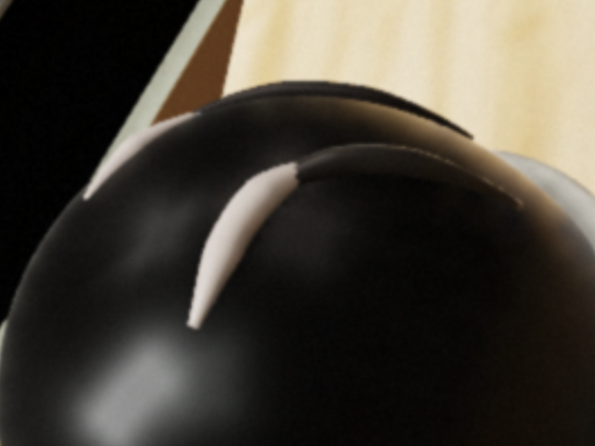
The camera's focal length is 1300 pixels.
Pick the farther one: the surface at (x=578, y=278) or the surface at (x=32, y=251). Answer: the surface at (x=32, y=251)
Tell me how far into the scene the surface at (x=573, y=352) sits, measured from the camera. Answer: 15.0 cm
Checking: how far is the surface at (x=82, y=296) from my camera right now? Answer: 15.0 cm
Looking at this photo, what's the depth of the surface at (x=481, y=318)? Answer: 14.4 cm
